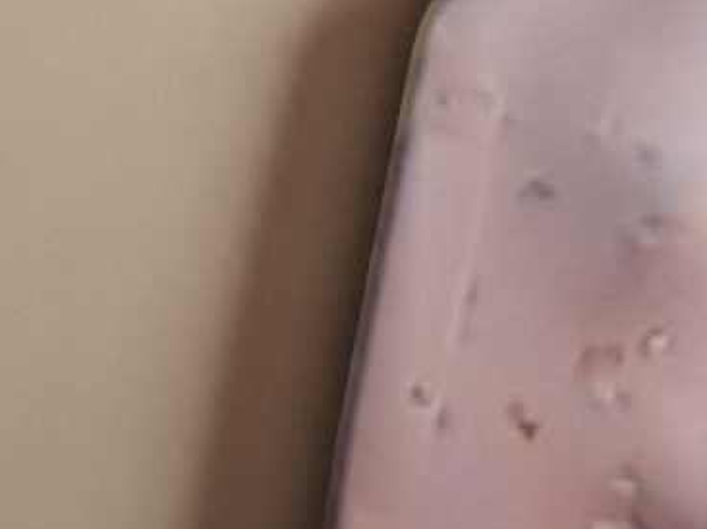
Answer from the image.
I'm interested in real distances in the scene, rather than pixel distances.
Prompt: how far point x=188, y=371 from point x=559, y=103
Response: 71mm

Prompt: Could you check if point x=124, y=222 is closer to the camera than 320mm?
Response: Yes

Prompt: How far does point x=167, y=338 lie from the point of view of this shot?
Response: 220mm

Prompt: How far does the camera sit from point x=105, y=143?
Response: 218mm

Prompt: checking depth order, point x=559, y=103 or point x=188, y=371 nearer the camera?
Response: Point x=559, y=103

